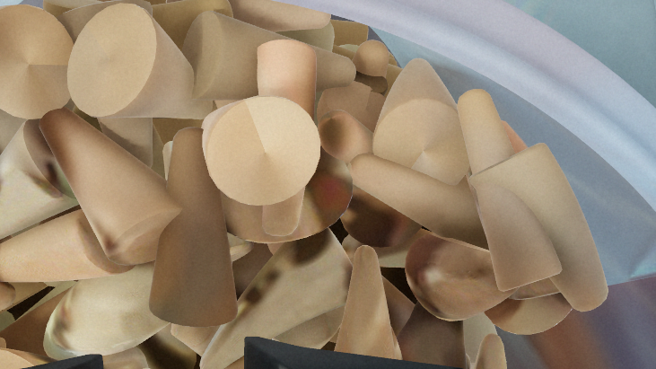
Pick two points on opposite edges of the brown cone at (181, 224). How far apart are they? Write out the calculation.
Real size ≈ 3.4 cm
Opposite edges: (171, 151), (196, 327)
Apparent size = √((196 - 171)² + (327 - 151)²) = 178 px
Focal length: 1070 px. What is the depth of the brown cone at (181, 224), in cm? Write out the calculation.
Distance = focal length × real size / apparent size = 1070 × 3.4 / 178 = 20.4 cm
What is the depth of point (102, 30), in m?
0.20
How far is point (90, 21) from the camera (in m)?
0.21
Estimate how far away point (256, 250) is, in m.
0.25
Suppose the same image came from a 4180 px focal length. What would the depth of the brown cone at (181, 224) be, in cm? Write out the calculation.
Distance = focal length × real size / apparent size = 4180 × 3.4 / 178 = 79.8 cm
